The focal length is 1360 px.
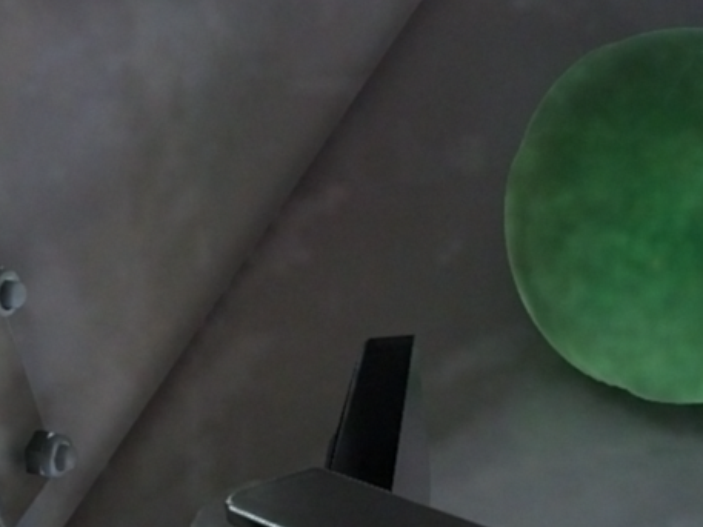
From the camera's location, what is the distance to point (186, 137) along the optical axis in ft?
0.83

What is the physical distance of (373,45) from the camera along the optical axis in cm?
34.4

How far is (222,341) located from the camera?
0.26 metres

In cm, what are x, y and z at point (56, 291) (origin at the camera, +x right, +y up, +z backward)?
(-4.5, -0.4, -21.8)

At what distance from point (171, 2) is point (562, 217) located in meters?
0.08

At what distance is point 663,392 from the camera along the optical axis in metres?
0.22

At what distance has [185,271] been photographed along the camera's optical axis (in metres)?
0.26

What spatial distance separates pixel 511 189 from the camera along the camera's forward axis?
0.23 m

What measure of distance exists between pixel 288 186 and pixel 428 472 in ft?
0.49

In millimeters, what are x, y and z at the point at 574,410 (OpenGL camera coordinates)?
(39, -26, -236)

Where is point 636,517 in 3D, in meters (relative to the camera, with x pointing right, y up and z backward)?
(0.046, -0.041, -0.214)

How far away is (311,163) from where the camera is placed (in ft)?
1.02

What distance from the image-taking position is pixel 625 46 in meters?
0.23

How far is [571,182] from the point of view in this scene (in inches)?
8.35
